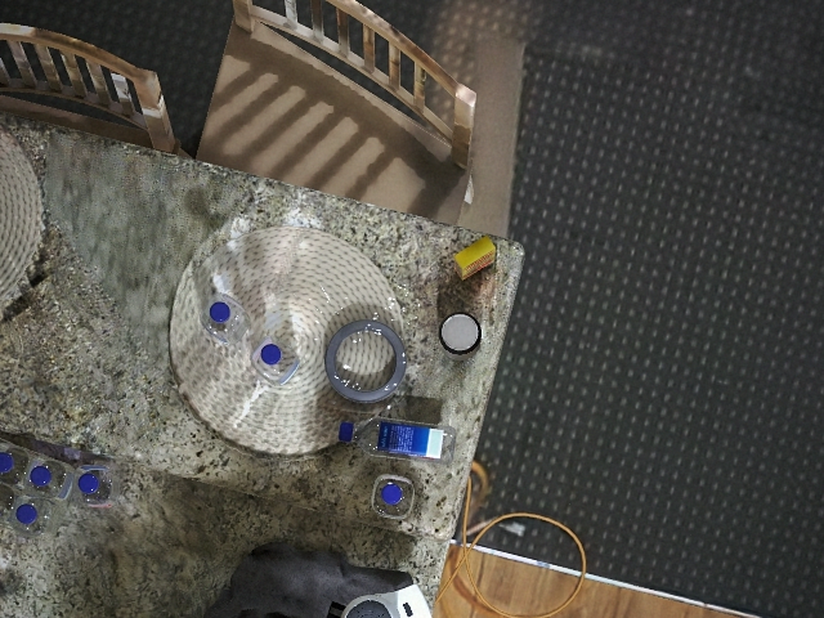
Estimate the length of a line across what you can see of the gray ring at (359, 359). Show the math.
Actual size ≈ 20.0 cm
Edges: (357, 286), (362, 413)
Apparent size = sqrt((362 - 357)^2 + (413 - 286)^2) = 127 px
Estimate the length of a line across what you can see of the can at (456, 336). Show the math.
Actual size ≈ 6.4 cm
Edges: (439, 336), (481, 336)
Apparent size = 481 - 439 = 42 px
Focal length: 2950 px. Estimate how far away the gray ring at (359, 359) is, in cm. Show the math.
Distance from the camera = focal length * actual size / apparent size = 2950 * 20.0 / 127 = 464.6 cm
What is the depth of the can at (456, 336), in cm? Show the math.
Distance from the camera = focal length * actual size / apparent size = 2950 * 6.4 / 42 = 449.5 cm
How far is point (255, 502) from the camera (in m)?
4.70
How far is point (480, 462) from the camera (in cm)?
555.3
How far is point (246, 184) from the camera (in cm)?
463.5
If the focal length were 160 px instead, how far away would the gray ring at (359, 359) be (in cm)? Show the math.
Distance from the camera = focal length * actual size / apparent size = 160 * 20.0 / 127 = 25.2 cm
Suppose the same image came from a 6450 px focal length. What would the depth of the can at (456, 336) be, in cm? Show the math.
Distance from the camera = focal length * actual size / apparent size = 6450 * 6.4 / 42 = 982.9 cm
